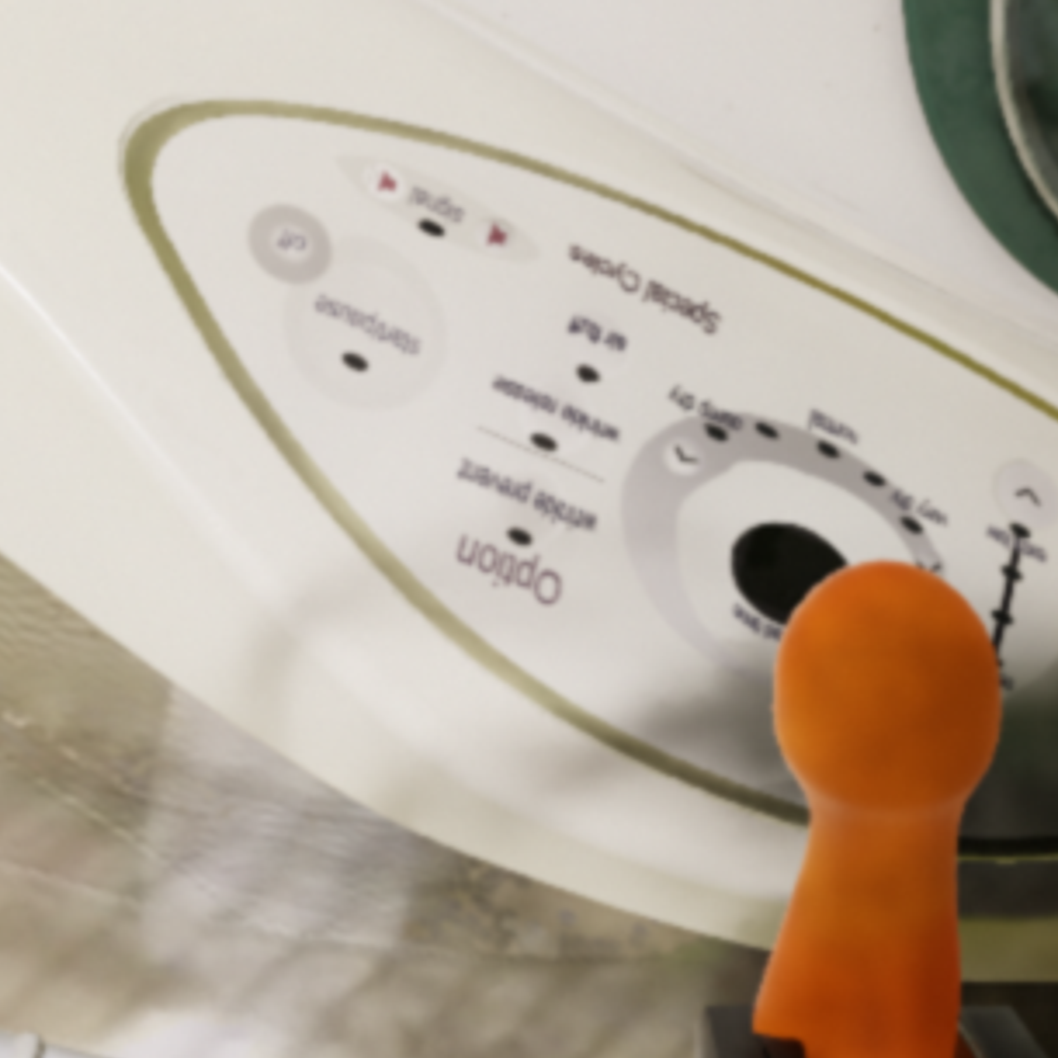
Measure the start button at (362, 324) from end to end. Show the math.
Actual size ≈ 2.9 cm
Edges: (319, 280), (412, 374)
Size in the image = √((412 − 319)² + (374 − 280)²) = 132 px
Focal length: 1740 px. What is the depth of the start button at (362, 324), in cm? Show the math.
Depth = focal length × actual size / size in the image = 1740 × 2.9 / 132 = 38.2 cm
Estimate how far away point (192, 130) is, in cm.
38.5
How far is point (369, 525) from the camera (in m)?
0.390
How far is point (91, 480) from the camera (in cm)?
38.7
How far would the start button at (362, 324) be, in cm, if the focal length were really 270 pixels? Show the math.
Depth = focal length × actual size / size in the image = 270 × 2.9 / 132 = 5.9 cm
